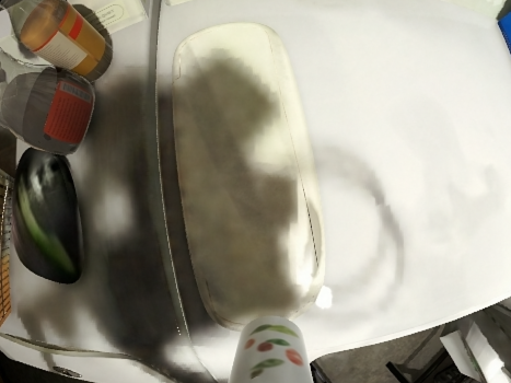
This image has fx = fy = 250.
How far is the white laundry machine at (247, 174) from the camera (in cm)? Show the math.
True size ≈ 12.6 cm
Endpoints: (179, 185), (315, 164)
Apparent size = √((315 − 179)² + (185 − 164)²) = 138 px
Distance = focal length × true size / apparent size = 250 × 12.6 / 138 = 22.8 cm
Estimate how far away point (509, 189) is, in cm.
22.5
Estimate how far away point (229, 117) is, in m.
0.218
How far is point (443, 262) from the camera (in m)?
0.232
